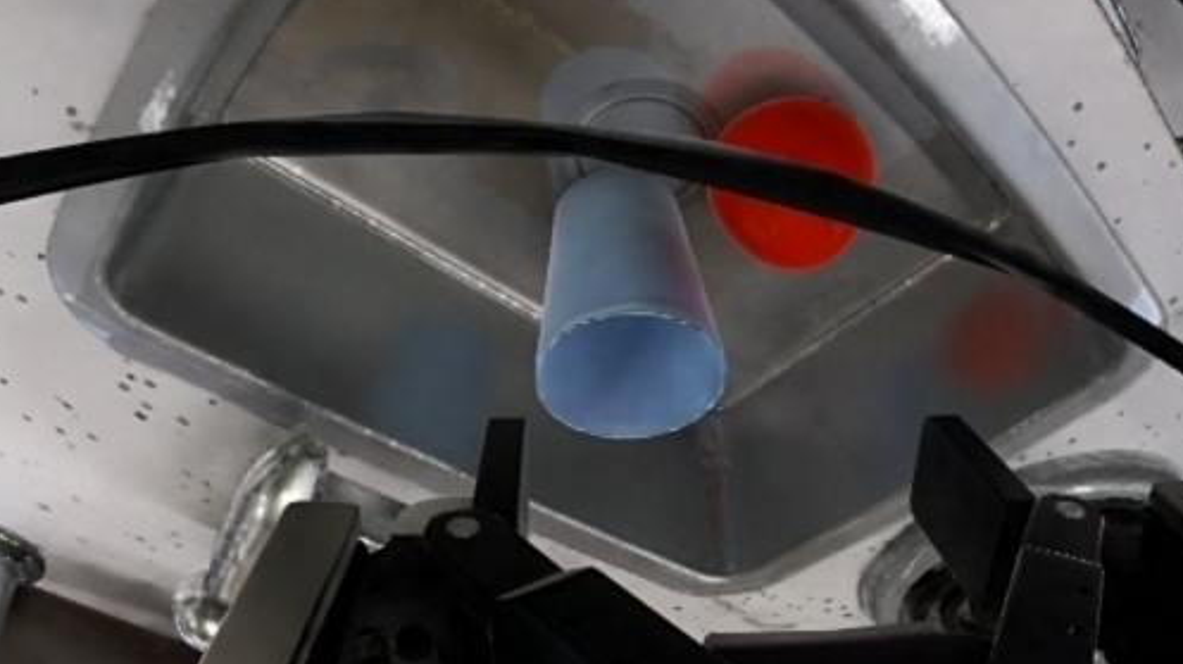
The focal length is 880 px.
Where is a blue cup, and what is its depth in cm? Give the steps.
Location: (598, 343)
Edge pixels: (572, 186), (649, 435)
Apparent size = sqrt((649 - 572)^2 + (435 - 186)^2) = 261 px
True size: about 7.4 cm
Distance from the camera = focal length * true size / apparent size = 880 * 7.4 / 261 = 25.0 cm
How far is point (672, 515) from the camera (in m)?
0.302
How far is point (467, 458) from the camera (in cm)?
25.1
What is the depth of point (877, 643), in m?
0.095
